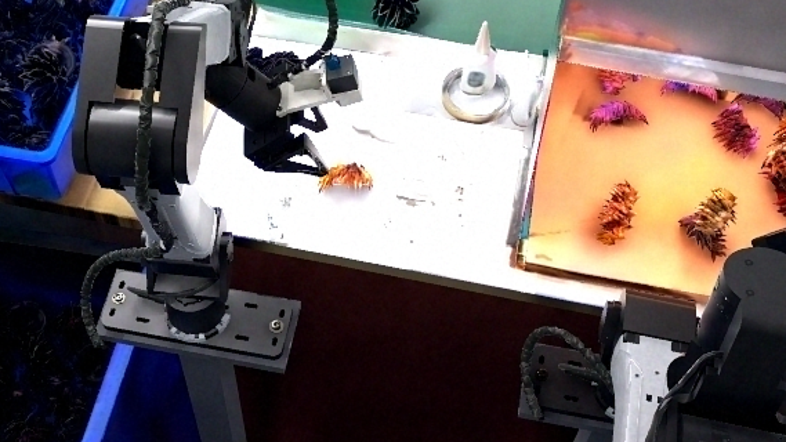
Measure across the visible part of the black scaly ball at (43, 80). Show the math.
Actual size: about 6.0 cm
Edge pixels: (36, 51), (49, 103)
Apparent size = sqrt((49 - 36)^2 + (103 - 51)^2) = 54 px
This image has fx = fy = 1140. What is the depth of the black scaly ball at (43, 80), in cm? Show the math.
Distance from the camera = focal length * actual size / apparent size = 1140 * 6.0 / 54 = 126.7 cm
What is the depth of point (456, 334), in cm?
209.0
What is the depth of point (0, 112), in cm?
131.0
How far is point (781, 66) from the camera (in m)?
1.03
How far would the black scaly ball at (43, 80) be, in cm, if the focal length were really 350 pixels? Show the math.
Distance from the camera = focal length * actual size / apparent size = 350 * 6.0 / 54 = 38.9 cm
